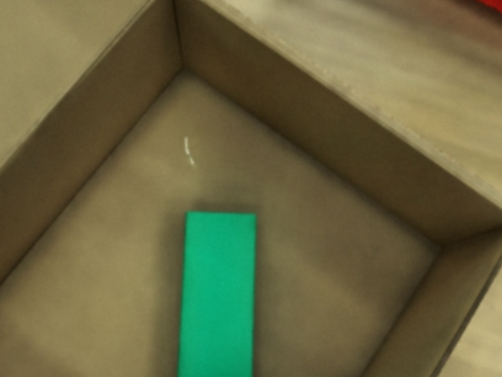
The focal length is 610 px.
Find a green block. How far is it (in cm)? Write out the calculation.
Pixel: (211, 249)
Opposite edges: (179, 330), (253, 332)
Size in pixels = √((253 - 179)² + (332 - 330)²) = 74 px
True size ≈ 2.8 cm
Distance = focal length · true size / size in pixels = 610 · 2.8 / 74 = 23.1 cm
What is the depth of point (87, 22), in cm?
20.3
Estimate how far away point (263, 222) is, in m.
0.264
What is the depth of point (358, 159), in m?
0.243
